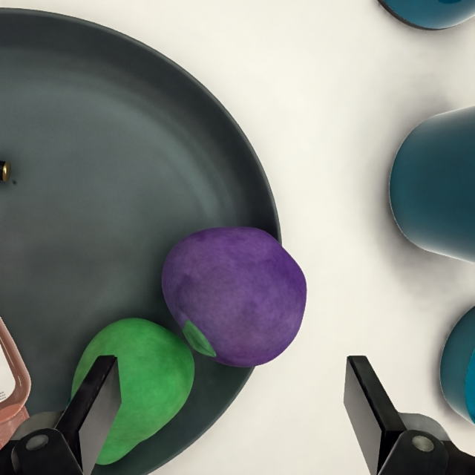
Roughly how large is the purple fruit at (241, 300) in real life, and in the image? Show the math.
Actual size ≈ 7.4 cm
Endpoints: (199, 230), (276, 357)
Size in pixels = √((276 − 199)² + (357 − 230)²) = 149 px
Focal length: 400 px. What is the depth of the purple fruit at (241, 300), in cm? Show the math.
Depth = focal length × actual size ÷ size in pixels = 400 × 7.4 ÷ 149 = 19.9 cm
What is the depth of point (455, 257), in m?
0.28
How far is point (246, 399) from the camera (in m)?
0.29
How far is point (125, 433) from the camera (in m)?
0.20
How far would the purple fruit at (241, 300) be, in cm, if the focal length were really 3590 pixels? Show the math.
Depth = focal length × actual size ÷ size in pixels = 3590 × 7.4 ÷ 149 = 178.3 cm
